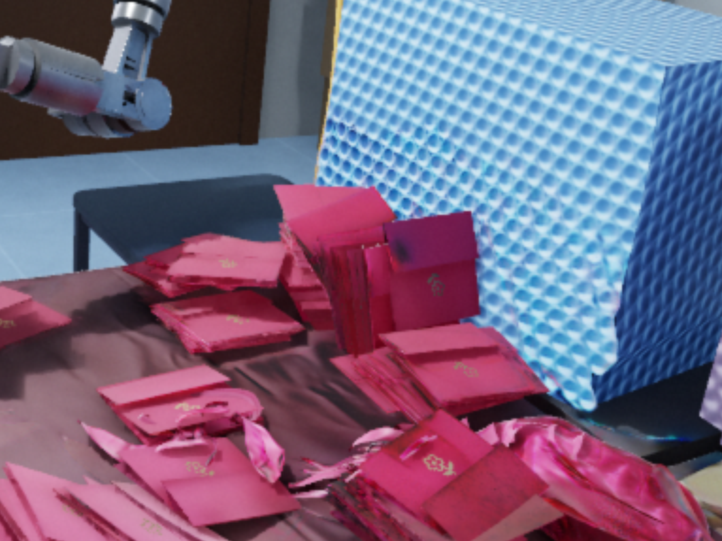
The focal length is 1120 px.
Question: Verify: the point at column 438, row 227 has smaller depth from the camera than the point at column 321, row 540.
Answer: no

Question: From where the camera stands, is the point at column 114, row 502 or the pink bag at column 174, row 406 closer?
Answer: the point at column 114, row 502

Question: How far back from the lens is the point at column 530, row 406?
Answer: about 133.8 cm

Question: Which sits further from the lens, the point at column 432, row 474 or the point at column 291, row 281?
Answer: the point at column 291, row 281

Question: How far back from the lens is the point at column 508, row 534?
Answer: about 99.8 cm

